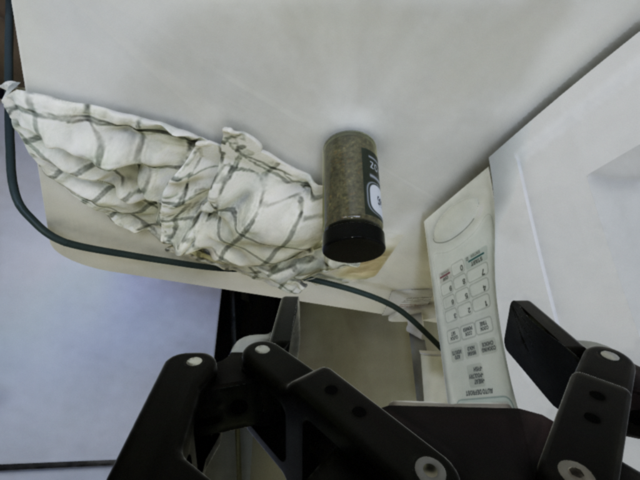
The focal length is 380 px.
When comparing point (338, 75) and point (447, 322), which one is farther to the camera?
point (447, 322)

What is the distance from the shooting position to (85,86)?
25.5cm

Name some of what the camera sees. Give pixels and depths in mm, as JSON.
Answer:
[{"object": "white checked cloth", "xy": [251, 198], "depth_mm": 341}]

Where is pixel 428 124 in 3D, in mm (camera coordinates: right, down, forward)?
(82, -87, 288)

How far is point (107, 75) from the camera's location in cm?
24.7

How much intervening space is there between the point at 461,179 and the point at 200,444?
1.041ft

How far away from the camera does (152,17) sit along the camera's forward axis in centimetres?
21.2

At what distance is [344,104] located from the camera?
10.62 inches

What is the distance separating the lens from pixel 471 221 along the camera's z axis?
0.315 meters

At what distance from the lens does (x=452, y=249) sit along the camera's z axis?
1.095 ft

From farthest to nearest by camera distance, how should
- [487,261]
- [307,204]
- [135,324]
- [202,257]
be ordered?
1. [135,324]
2. [202,257]
3. [307,204]
4. [487,261]

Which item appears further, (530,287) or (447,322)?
(447,322)

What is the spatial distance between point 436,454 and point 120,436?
113.6 cm

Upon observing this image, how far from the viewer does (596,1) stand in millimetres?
204

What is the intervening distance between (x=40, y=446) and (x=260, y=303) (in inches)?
39.71

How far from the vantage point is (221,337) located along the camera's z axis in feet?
6.637

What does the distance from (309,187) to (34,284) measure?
98.9cm

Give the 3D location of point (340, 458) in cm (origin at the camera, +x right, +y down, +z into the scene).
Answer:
(0.4, 4.5, 7.8)
